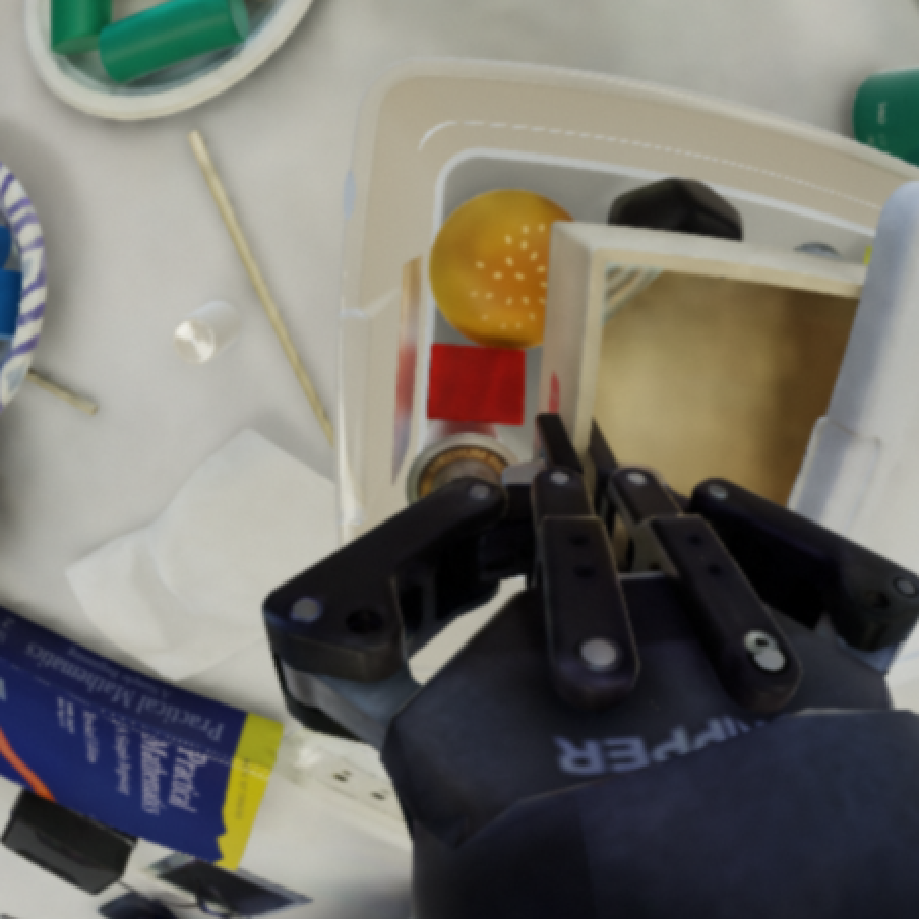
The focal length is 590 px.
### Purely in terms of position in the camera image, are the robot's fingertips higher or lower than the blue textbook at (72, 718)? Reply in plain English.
In the camera image, the robot's fingertips appear higher than the blue textbook at (72, 718).

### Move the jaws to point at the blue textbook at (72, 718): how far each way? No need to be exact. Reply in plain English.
Needs 29 centimetres left and 23 centimetres down to point at the blue textbook at (72, 718).

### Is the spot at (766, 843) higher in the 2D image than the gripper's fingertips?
No.

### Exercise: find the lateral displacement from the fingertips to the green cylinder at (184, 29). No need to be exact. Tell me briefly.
Roughly 14 centimetres left for the green cylinder at (184, 29).

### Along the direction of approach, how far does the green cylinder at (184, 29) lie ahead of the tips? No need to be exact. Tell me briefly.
Roughly 8 centimetres ahead of the tips.

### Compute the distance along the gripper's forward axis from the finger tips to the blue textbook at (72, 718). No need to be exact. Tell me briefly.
4 centimetres forward.

